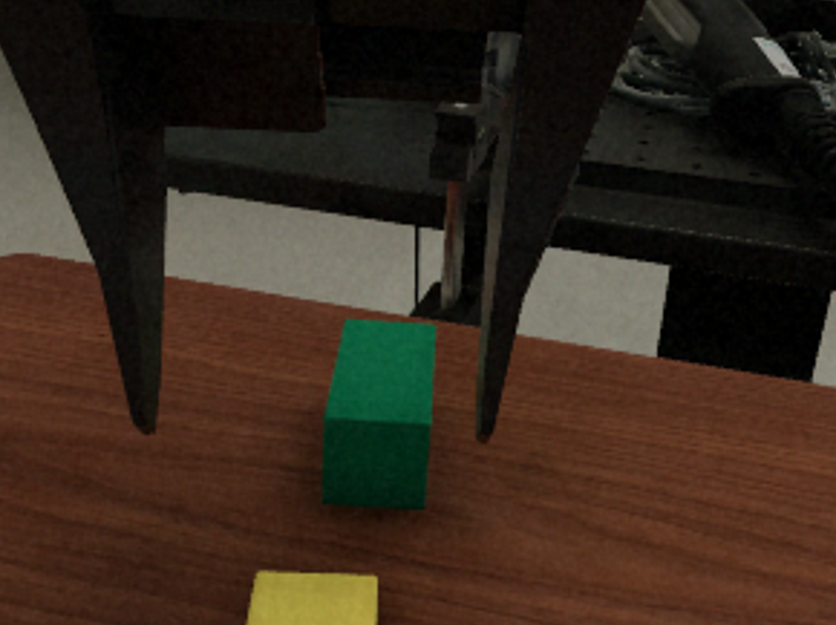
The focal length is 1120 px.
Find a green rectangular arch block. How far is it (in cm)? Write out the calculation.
Pixel: (364, 459)
Edges: (326, 411), (431, 417)
Apparent size = √((431 - 326)² + (417 - 411)²) = 105 px
Physical size ≈ 2.9 cm
Depth = focal length · physical size / apparent size = 1120 · 2.9 / 105 = 30.9 cm
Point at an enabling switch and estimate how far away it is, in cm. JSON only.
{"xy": [684, 21], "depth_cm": 57.0}
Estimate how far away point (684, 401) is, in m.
0.38
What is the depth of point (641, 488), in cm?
33.4
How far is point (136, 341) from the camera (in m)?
0.24
